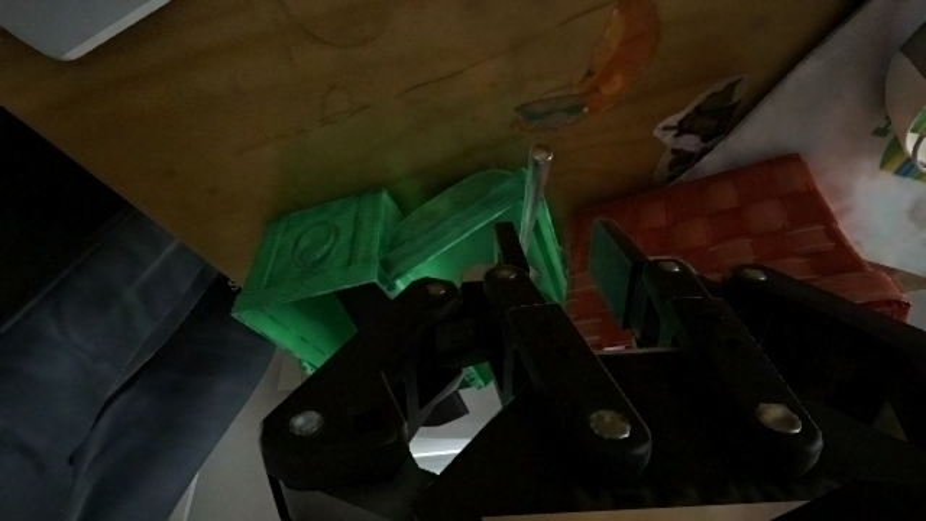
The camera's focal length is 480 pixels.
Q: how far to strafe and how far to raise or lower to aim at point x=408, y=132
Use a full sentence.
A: Before approaching point x=408, y=132, the arm must first move 2 inches to the left and 1 inch up.
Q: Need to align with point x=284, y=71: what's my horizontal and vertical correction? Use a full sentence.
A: The lateral and vertical move bringing the gripper in line with point x=284, y=71 is 4 inches to the left and 2 inches up.
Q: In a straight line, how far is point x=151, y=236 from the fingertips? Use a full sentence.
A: Right now, point x=151, y=236 is 14 inches from the gripper tips.
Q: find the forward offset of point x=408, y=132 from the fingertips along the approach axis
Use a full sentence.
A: Projected onto the approach axis, the distance from the fingertips to point x=408, y=132 comes to 3 inches.
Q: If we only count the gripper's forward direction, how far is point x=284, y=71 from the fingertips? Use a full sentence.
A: The approach depth from the fingertips to point x=284, y=71 is about 2 inches.
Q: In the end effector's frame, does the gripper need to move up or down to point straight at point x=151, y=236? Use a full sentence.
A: To aim directly at point x=151, y=236, the end effector must shift, in its own frame, down.
